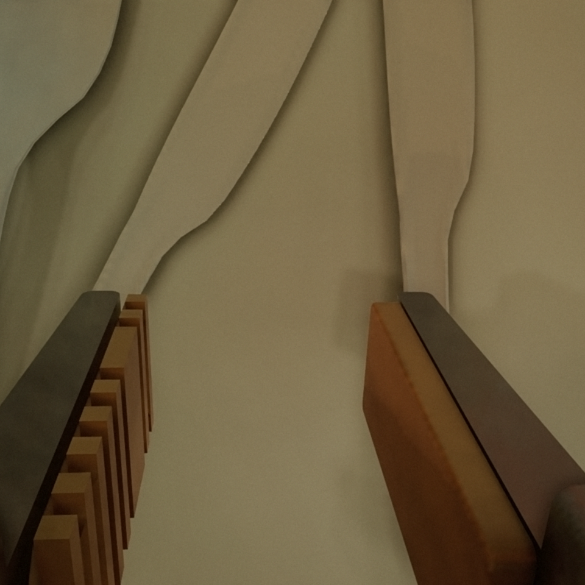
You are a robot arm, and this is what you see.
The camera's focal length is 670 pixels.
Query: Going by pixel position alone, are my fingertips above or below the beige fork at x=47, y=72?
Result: below
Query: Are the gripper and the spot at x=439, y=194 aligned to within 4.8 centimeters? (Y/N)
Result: Y
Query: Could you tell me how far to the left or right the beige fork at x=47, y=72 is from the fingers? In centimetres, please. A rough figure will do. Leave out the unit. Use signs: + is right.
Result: -4
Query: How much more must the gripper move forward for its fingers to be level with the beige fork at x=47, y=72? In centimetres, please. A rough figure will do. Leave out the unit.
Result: 6
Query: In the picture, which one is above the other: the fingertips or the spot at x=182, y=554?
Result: the fingertips
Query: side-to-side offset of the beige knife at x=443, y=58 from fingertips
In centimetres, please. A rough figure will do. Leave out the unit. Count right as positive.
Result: 3
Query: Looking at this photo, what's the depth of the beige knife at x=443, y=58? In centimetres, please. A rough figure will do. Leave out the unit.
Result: 12
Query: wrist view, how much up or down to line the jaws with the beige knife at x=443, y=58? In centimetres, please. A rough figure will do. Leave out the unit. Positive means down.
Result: -3
